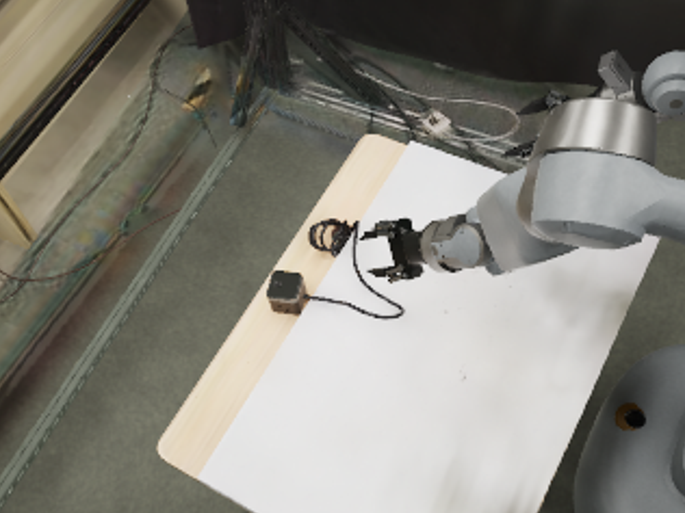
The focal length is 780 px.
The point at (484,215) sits 3.0 ft from the camera.
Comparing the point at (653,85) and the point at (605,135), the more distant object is the point at (653,85).
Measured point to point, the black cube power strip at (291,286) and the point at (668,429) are 2.8 ft apart.
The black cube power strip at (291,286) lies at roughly 4.6 ft from the camera.
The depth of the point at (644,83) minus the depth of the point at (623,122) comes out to 2.2 ft.
